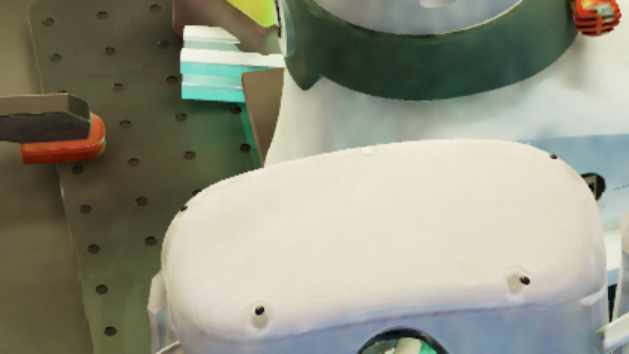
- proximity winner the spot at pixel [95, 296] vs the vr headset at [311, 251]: vr headset at [311, 251]
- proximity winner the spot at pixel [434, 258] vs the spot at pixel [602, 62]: spot at pixel [434, 258]
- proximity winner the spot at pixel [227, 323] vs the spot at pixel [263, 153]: spot at pixel [227, 323]
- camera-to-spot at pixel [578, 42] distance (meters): 1.51
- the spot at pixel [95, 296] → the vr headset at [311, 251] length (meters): 0.29
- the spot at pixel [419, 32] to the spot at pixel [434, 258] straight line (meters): 0.17
